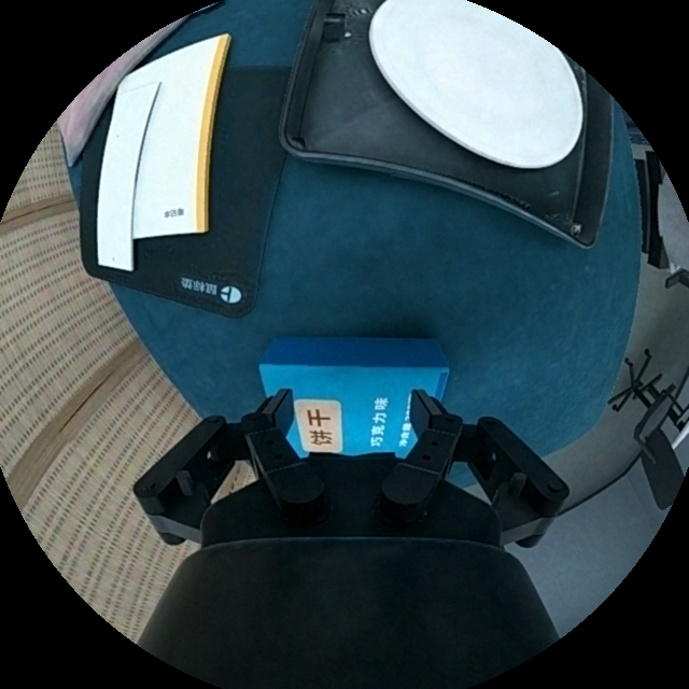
Prompt: My fingers vs the thin white notebook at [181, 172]: how far apart, left to right, in millimetres?
Response: left: 152

Prompt: For the thin white rectangle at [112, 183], what's the left/right correction for the gripper, in millimetres?
Response: left: 254

Prompt: Would you say the spot at [225, 314] is less than 72 mm from the gripper's fingertips? (Y/N)
Response: N

Prompt: left/right distance from the fingertips to the white plate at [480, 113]
I need it in millimetres.
Response: right: 108

Prompt: need to line up on the spot at [307, 346], how much each way
I need it in millimetres.
Response: left: 41; up: 18

